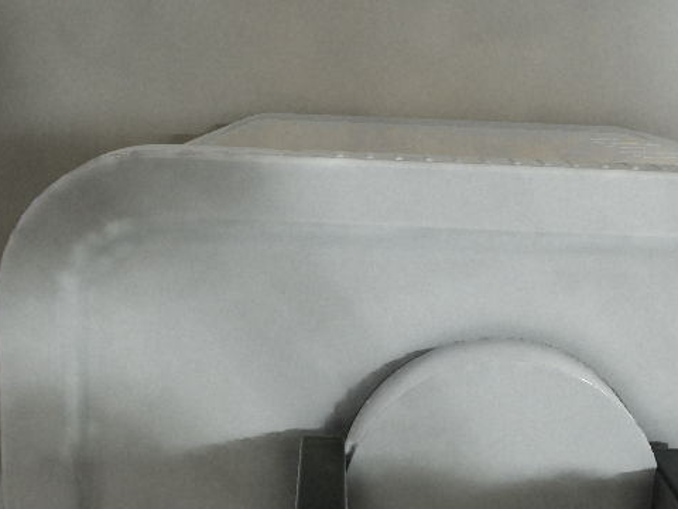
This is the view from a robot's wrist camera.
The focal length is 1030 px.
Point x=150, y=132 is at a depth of 326 millimeters.
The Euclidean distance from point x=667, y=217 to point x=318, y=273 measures 54 millimeters.
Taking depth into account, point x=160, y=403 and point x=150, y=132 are 176 millimeters apart.
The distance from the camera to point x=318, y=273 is 160 millimeters.
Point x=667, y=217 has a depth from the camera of 155 millimeters.
